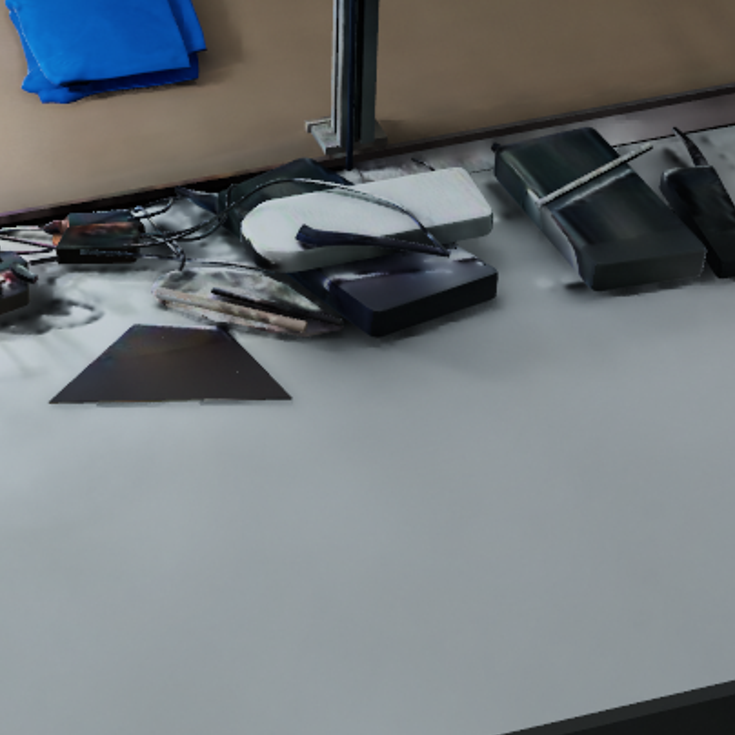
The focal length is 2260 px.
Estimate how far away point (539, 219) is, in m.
2.442
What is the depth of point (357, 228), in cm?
234.0
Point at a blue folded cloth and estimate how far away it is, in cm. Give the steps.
Position in the image: (142, 6)
Opposite edges: (23, 50), (198, 17)
Size in the image = √((198 − 23)² + (50 − 17)²) = 178 px
True size ≈ 20.4 cm
Depth = focal length × true size / size in the image = 2260 × 20.4 / 178 = 259.0 cm
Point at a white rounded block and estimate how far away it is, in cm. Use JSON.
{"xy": [372, 213], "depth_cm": 235.5}
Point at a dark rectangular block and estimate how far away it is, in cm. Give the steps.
Position in the image: (393, 279)
Opposite edges: (329, 306), (498, 274)
Size in the image = √((498 − 329)² + (306 − 274)²) = 172 px
True size ≈ 17.8 cm
Depth = focal length × true size / size in the image = 2260 × 17.8 / 172 = 233.9 cm
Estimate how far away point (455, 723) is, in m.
2.027
